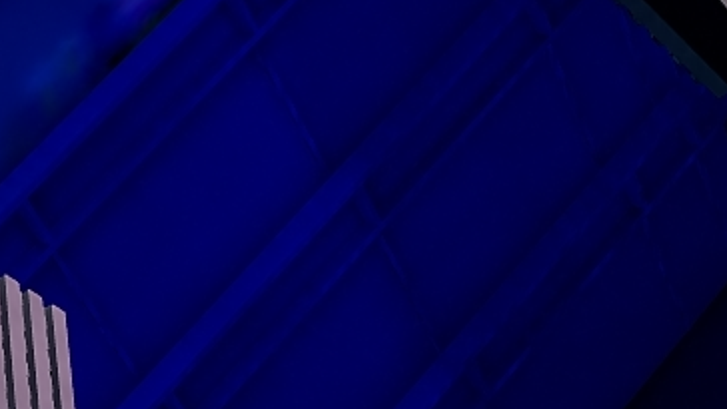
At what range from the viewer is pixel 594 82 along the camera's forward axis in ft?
4.805

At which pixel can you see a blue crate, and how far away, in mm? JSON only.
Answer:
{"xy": [584, 368], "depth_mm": 1513}

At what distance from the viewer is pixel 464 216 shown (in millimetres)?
1420

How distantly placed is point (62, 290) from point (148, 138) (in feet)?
0.278

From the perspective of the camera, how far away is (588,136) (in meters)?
1.471

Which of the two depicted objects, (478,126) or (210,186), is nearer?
(210,186)

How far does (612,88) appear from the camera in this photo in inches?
58.18

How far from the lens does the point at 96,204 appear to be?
123.6 centimetres

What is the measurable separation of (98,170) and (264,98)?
107mm

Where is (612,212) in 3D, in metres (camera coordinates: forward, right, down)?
(1.485, 0.144, 0.005)

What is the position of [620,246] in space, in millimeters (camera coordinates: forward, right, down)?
(1482, 149, 24)

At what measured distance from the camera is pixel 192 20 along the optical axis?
1.238m

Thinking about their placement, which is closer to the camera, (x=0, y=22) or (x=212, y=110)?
(x=0, y=22)

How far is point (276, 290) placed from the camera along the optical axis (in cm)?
133.3

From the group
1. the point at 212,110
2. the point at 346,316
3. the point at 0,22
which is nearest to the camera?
the point at 0,22

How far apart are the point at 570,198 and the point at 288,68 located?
0.787 feet

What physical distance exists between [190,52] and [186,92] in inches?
0.78

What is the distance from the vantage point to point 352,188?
132.8cm
